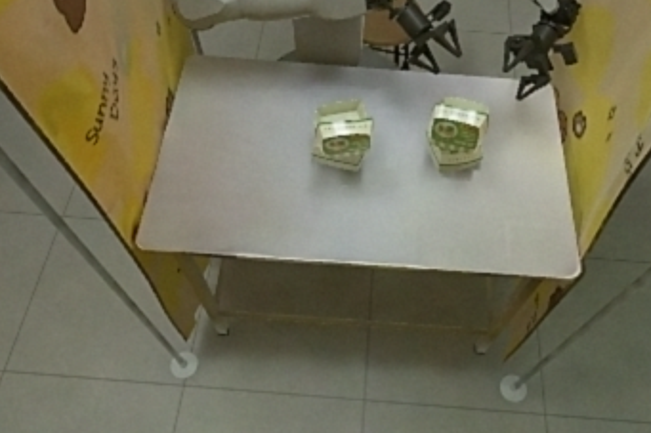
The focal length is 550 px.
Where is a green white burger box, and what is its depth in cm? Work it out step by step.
Location: (350, 126)
Edges: (315, 131), (373, 125)
Apparent size = √((373 - 315)² + (131 - 125)²) = 58 px
Physical size ≈ 12.4 cm
Distance = focal length × physical size / apparent size = 550 × 12.4 / 58 = 117.6 cm
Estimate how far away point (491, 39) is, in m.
2.657
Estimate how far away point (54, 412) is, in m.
1.768
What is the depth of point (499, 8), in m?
2.764
